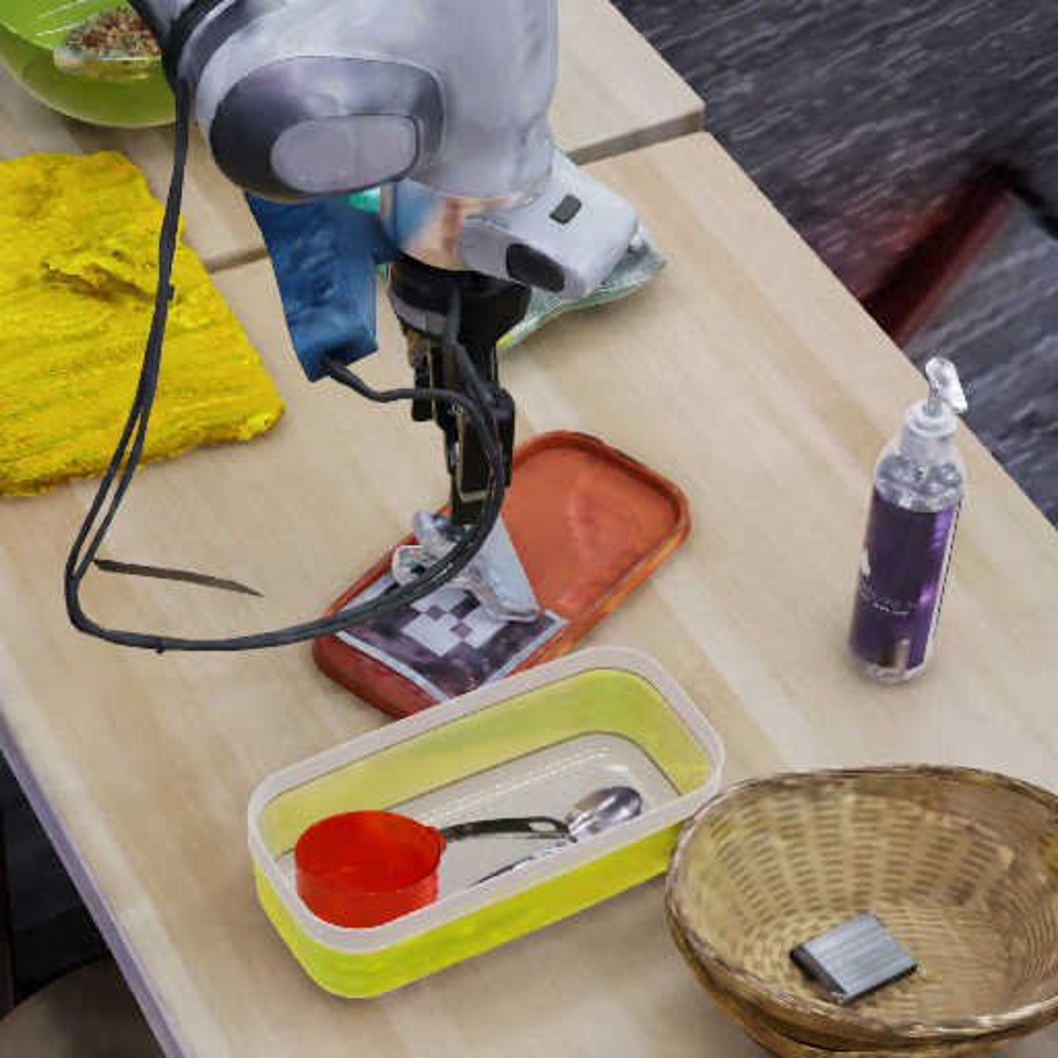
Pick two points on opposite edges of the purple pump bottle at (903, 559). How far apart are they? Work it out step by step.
True span ≈ 4.7 cm
Edge pixels: (861, 551), (948, 568)
Span in pixels = sqrt((948 - 861)^2 + (568 - 551)^2) = 89 px
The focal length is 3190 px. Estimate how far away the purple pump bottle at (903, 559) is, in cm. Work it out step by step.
Distance = focal length * true span / span in pixels = 3190 * 4.7 / 89 = 168.5 cm
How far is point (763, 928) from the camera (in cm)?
159.5
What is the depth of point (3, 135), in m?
2.04
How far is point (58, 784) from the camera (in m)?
1.67
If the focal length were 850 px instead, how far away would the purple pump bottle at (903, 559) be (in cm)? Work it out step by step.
Distance = focal length * true span / span in pixels = 850 * 4.7 / 89 = 44.9 cm
